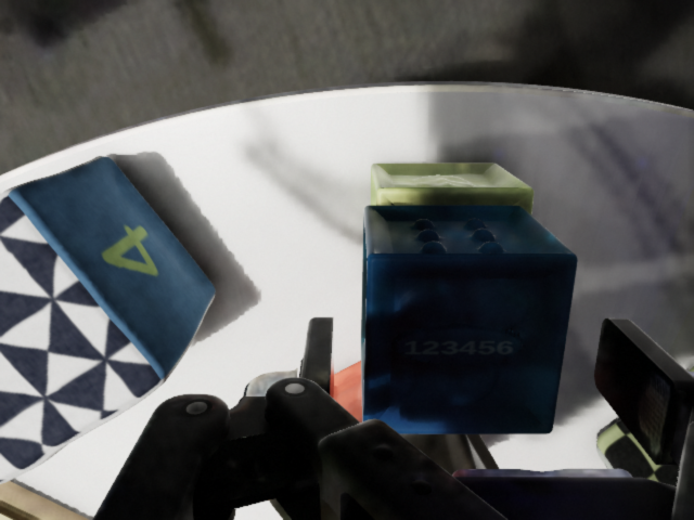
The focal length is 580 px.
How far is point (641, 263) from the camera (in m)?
0.260
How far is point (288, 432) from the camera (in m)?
0.108
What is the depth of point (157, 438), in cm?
10.2
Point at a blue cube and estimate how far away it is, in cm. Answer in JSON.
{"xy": [427, 330], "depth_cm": 15.5}
